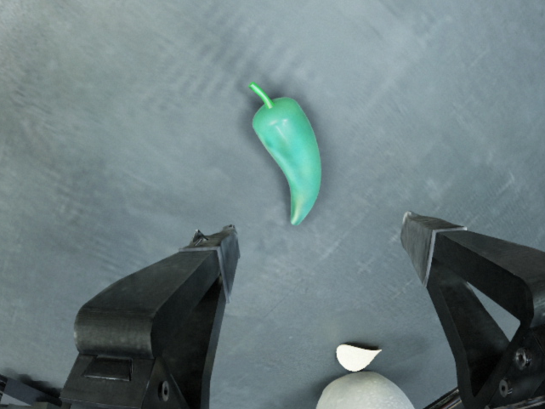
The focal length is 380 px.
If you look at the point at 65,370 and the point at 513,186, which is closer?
the point at 513,186

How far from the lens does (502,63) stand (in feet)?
0.709

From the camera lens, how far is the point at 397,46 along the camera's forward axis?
206mm

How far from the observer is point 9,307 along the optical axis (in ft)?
0.901

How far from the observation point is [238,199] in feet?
0.815

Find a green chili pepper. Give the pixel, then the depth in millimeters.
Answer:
[298, 159], 208 millimeters

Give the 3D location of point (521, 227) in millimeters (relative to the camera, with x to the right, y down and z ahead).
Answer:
(233, 20, 299)

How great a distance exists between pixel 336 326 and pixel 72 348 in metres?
0.253

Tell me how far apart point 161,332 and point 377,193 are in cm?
21.2

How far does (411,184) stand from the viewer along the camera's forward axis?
0.850 feet

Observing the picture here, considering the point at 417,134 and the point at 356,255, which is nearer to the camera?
the point at 417,134

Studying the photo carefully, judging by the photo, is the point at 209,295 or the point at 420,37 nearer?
the point at 209,295

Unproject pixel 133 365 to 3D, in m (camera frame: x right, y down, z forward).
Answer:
(-0.029, 0.033, 0.070)

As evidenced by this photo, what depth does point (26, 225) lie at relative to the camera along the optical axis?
0.236 meters

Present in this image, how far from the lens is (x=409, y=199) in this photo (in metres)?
0.266

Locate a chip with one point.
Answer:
[354, 363]

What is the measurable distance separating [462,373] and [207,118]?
185 millimetres

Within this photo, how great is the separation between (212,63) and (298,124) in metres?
0.060

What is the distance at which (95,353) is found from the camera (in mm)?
72
